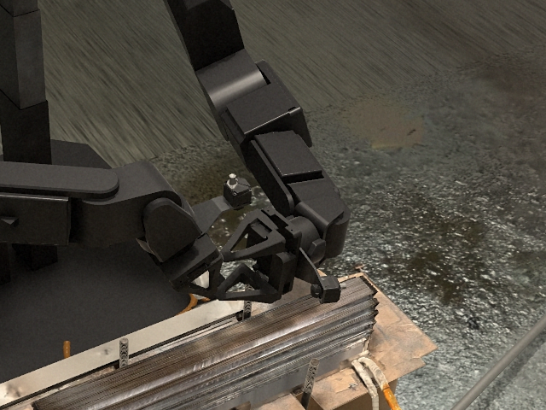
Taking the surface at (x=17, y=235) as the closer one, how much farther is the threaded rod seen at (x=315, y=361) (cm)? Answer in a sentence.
Seen from the camera, the threaded rod seen at (x=315, y=361) lies further off than the surface at (x=17, y=235) by about 23 centimeters.
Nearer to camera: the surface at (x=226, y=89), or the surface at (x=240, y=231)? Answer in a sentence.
Between the surface at (x=226, y=89) and the surface at (x=240, y=231), the one that comes first in depth is the surface at (x=240, y=231).
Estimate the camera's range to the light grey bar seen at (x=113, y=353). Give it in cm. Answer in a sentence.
The range from the camera to the light grey bar seen at (x=113, y=353) is 141 centimeters.
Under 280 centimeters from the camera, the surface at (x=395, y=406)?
yes
